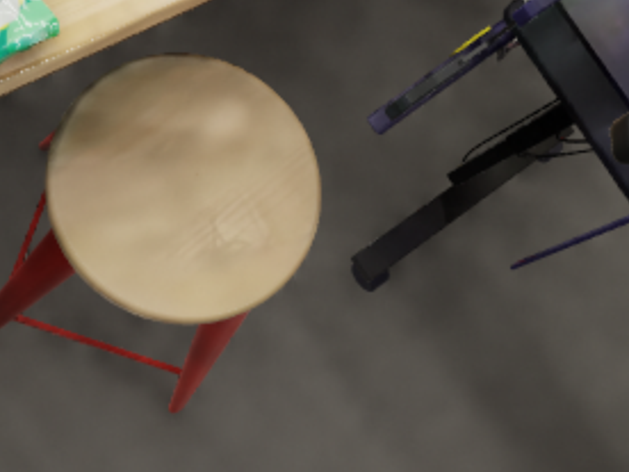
dist the wooden stool @ [144, 174] to point [17, 1], in feet?
About 1.3 ft

What's the depth to the wooden stool @ [144, 174], in feet?
About 4.4 ft

I'm wondering how far point [108, 229] is from point [53, 64]. (Unit: feet)
About 1.1 ft

How far away does point [108, 229] sit from the point where this was shot, in feet?
About 4.4 ft

Let me check the distance from point [260, 293] to point [146, 247]. (Unit: feet)
About 0.5 ft

Estimate the distance from the camera to point [226, 279]. (Unit: feet)
About 4.5 ft

